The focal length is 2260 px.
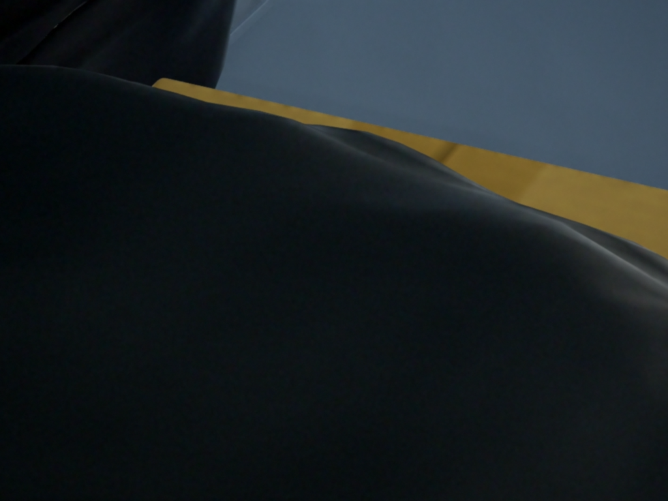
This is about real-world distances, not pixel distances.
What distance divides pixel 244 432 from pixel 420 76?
0.41 meters

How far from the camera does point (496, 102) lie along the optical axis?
74.3 cm

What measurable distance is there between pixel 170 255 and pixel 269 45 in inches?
15.61

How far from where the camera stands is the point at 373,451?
1.157 feet

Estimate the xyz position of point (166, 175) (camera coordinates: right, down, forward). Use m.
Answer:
(-0.030, -0.014, 0.408)

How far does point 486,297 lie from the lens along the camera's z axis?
37.8 cm

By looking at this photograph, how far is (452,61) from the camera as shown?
2.509ft

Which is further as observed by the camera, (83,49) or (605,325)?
(83,49)

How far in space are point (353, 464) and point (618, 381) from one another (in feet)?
0.16

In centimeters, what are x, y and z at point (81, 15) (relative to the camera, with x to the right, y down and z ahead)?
(-6.3, -5.8, 55.9)

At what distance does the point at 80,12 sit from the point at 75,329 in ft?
0.66

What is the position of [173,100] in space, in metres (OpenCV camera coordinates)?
(-0.031, -0.029, 0.435)

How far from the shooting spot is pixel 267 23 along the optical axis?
2.593 feet

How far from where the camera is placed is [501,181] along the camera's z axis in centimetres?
51.4

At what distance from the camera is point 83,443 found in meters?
0.35

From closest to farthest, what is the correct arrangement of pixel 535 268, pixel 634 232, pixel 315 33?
pixel 535 268 → pixel 634 232 → pixel 315 33

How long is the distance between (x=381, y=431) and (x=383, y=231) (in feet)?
0.16

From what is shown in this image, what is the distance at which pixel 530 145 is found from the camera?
0.72 metres

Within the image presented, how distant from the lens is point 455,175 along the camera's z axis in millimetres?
437

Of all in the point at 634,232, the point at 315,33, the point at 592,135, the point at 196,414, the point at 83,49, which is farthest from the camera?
the point at 315,33

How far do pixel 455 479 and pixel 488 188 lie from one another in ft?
0.56

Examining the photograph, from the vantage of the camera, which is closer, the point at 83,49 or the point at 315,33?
the point at 83,49
